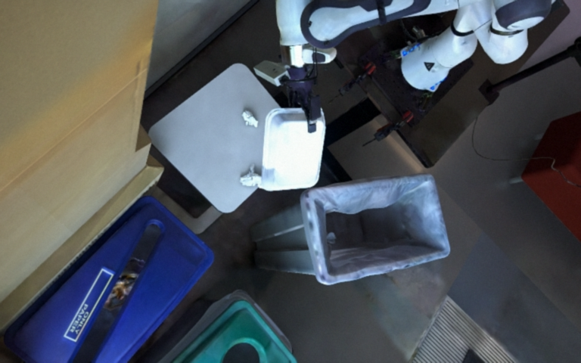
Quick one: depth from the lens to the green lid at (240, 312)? It's about 1.24m away.
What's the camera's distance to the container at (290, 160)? The container at (290, 160) sits about 1.12m away.
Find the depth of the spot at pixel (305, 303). It's about 2.02m away.
